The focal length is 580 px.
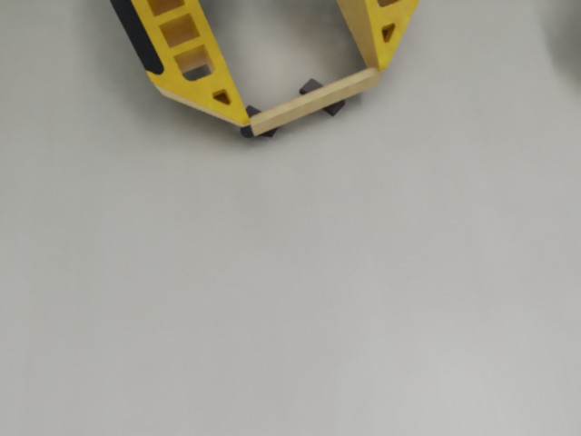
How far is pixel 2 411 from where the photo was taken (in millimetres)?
195

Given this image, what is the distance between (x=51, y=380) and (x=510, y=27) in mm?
233

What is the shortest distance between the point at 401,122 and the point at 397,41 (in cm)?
3.7

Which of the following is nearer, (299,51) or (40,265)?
(40,265)

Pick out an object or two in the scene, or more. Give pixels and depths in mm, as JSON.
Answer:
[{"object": "long flat tan block", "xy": [337, 90], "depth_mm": 215}]

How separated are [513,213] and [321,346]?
8.9 cm

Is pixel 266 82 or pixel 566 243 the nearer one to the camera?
pixel 566 243

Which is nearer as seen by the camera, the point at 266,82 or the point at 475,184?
the point at 475,184

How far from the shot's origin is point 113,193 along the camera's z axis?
227 mm

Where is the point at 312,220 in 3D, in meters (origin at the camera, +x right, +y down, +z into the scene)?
(0.008, 0.001, 0.221)

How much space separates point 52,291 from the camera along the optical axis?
211 mm

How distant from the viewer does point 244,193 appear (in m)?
0.226

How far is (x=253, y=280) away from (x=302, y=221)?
29 millimetres

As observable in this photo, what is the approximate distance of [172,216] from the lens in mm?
222

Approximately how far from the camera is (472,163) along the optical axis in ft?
0.753

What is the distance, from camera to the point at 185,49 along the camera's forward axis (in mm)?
194

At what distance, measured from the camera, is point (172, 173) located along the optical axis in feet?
0.754

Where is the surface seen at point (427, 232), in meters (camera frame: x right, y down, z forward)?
(0.051, 0.005, 0.218)
